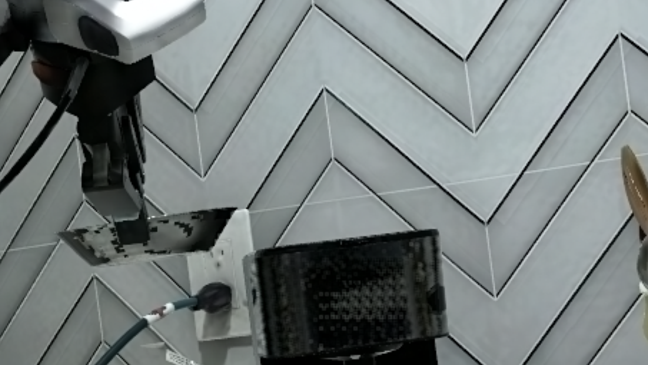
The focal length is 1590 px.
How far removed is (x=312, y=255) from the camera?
1167mm

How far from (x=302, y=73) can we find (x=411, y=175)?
15.1cm

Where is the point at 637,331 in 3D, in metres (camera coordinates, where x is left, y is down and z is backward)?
(-0.271, 0.129, -1.359)

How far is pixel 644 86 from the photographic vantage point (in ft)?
4.441

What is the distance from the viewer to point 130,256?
1135 millimetres

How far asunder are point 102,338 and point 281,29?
37.6 centimetres

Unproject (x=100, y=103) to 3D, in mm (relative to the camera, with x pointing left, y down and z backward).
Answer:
(141, -50, -1021)

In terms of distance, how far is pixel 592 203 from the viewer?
4.522 feet

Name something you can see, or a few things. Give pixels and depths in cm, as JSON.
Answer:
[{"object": "silver dish", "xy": [165, 236], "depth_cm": 112.9}, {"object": "coffee maker", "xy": [374, 294], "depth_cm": 117.4}]

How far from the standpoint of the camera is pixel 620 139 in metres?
1.365

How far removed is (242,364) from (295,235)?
0.141m

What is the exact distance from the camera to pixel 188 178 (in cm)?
159.3

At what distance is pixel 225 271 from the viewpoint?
1.562 meters

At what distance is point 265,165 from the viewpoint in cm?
154.7
